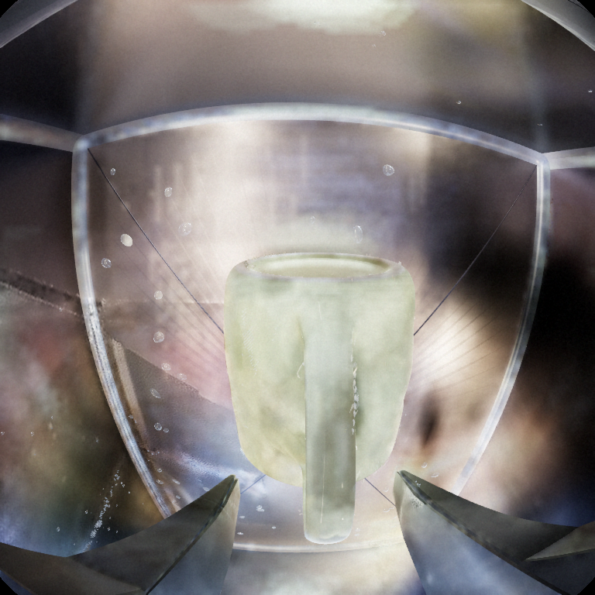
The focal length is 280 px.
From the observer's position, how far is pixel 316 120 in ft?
0.455

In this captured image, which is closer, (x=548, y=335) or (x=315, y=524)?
(x=315, y=524)

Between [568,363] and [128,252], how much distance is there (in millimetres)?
308

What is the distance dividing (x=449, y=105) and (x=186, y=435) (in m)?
0.292

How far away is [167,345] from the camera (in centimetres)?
17.9

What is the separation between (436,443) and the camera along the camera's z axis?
0.688ft

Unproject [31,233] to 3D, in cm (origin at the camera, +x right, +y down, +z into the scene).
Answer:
(-15.3, -3.7, 10.8)

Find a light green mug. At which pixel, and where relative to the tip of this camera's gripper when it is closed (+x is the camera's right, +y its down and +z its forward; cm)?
(346, 379), offset (0.6, -4.2, -0.2)

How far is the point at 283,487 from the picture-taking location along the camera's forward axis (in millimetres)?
224

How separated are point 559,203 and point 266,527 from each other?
1.369 feet

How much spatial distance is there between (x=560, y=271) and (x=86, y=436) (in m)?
0.364

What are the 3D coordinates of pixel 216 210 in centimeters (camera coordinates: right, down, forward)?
(-4.7, -5.1, 15.4)

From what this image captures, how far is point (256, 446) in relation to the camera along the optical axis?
109 mm

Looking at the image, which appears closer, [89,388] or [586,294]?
[586,294]

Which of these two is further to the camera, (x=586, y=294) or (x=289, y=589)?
(x=289, y=589)

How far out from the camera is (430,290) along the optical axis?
0.557 ft

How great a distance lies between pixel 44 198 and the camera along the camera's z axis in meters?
0.114

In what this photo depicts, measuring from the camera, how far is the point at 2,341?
88 millimetres
